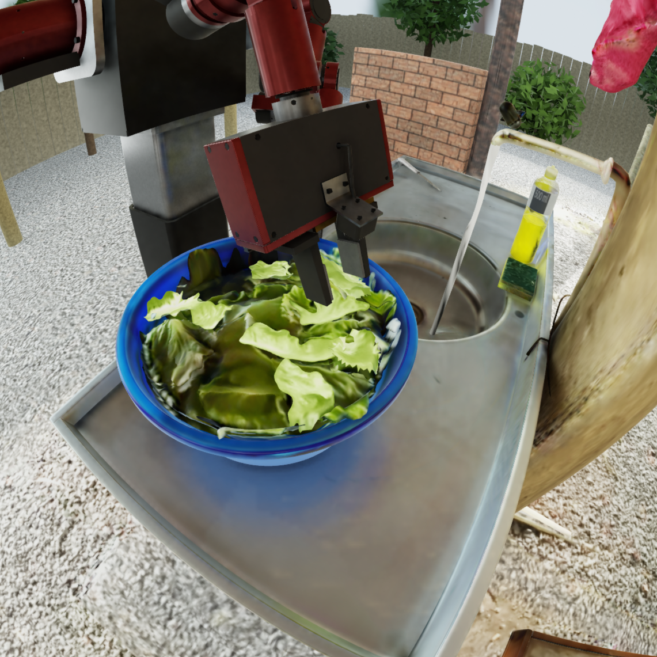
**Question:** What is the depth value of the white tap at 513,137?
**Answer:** 39.6 cm

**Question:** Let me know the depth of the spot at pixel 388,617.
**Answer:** 26.7 cm

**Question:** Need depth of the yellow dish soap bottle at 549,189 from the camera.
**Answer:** 58.6 cm

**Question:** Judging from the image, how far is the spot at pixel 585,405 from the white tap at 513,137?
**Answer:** 35.9 cm

